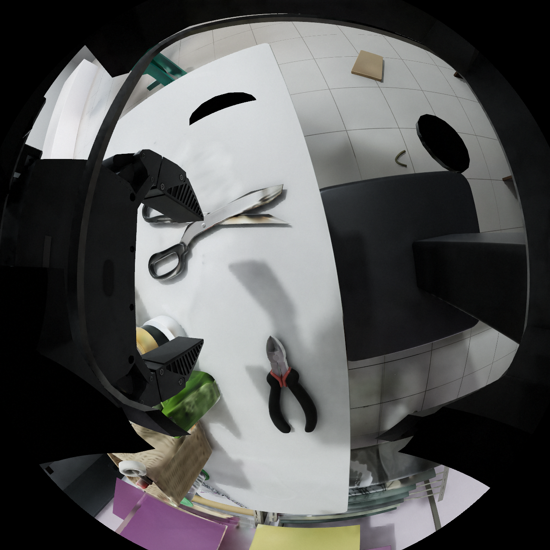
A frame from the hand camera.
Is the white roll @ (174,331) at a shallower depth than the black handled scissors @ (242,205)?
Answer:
nope
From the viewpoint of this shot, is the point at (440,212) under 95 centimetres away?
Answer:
yep
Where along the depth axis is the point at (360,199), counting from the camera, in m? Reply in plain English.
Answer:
The point at (360,199) lies at roughly 0.552 metres from the camera.
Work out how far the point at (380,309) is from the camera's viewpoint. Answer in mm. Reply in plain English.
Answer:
From where the picture was taken, the point at (380,309) is about 585 millimetres away.
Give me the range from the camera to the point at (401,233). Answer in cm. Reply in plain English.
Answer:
The estimated depth of the point at (401,233) from the camera is 53.9 centimetres.
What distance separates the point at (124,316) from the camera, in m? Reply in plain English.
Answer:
The point at (124,316) appears at a camera distance of 0.067 metres.
